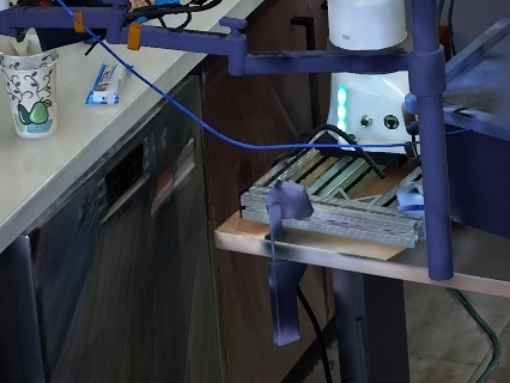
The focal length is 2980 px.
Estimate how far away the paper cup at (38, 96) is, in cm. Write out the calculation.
True size ≈ 6.9 cm
Endpoints: (8, 100), (56, 94)
Size in the image = sqrt((56 - 8)^2 + (100 - 94)^2) = 48 px
Depth = focal length * true size / size in the image = 2980 * 6.9 / 48 = 428.4 cm
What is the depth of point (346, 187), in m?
4.24
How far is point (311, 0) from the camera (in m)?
5.16
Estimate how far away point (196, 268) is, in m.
4.74
